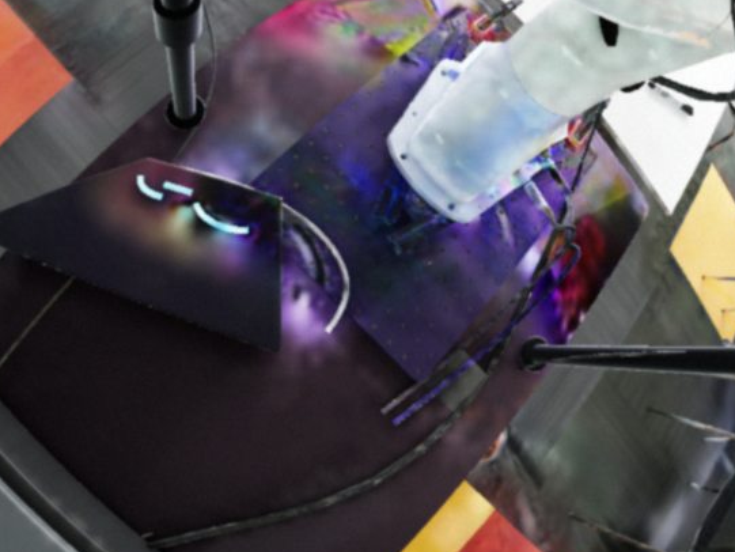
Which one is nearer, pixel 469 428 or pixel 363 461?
pixel 363 461

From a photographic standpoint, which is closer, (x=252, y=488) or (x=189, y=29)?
(x=189, y=29)

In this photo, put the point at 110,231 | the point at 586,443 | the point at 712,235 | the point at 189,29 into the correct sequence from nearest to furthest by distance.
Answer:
the point at 189,29
the point at 110,231
the point at 586,443
the point at 712,235

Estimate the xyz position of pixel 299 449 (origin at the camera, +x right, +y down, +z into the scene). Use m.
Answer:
(-0.076, 0.198, 0.552)

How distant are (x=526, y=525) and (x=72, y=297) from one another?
5.087ft

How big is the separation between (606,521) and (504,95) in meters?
1.736

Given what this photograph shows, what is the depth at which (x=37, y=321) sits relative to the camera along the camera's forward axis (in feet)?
1.567

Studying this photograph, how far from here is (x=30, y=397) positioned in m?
0.466

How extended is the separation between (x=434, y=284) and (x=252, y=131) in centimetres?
28.5

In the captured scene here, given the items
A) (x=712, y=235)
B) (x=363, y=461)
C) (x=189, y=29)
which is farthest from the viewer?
(x=712, y=235)

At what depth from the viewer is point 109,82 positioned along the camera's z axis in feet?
4.118

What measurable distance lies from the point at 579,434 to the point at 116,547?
155.9 centimetres

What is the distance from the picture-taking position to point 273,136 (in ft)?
1.907

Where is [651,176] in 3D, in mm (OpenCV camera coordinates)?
(537, -189, 844)

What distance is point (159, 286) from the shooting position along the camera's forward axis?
18.51 inches

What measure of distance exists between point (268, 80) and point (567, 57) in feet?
1.166

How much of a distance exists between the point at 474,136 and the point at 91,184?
15.67 inches

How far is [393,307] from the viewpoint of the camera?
0.590 meters

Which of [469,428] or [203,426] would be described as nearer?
[203,426]

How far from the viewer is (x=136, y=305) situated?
51.5 cm

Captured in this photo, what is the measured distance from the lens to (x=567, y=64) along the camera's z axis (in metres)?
0.407

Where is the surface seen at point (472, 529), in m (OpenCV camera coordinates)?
(0.338, 0.793, 1.438)

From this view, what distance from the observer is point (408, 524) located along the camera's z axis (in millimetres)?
580
